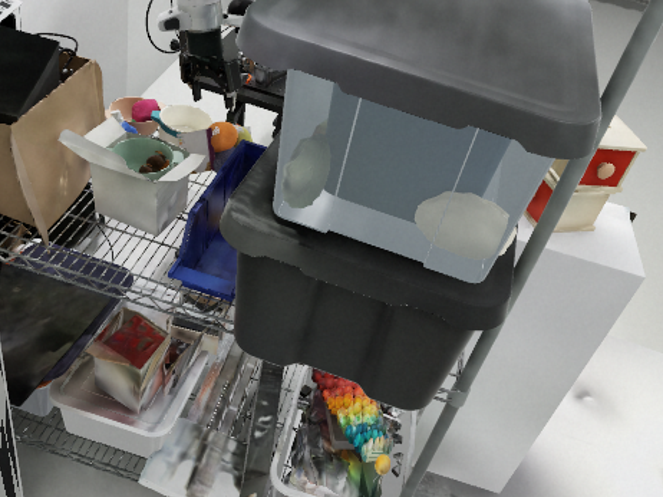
The distance from the camera to the spot at [302, 477] exceeds that to the spot at [530, 267] by 0.565 m.
Comparing the dark lid at [393, 13] with the white cardboard box at [114, 196], the object at greater depth is the white cardboard box.
Looking through the camera, the spot at [475, 368] is about 1.151 m away.
The range from the camera to the spot at [197, 279] is 1.197 m.
Seen from the camera, of the spot at [261, 377] and the spot at [340, 48] the further one is the spot at [261, 377].
In camera coordinates, the spot at [129, 356] has a depth of 1.448 m.
Between the white cardboard box at [114, 196] and the spot at [475, 368], the distance is 0.747 m.
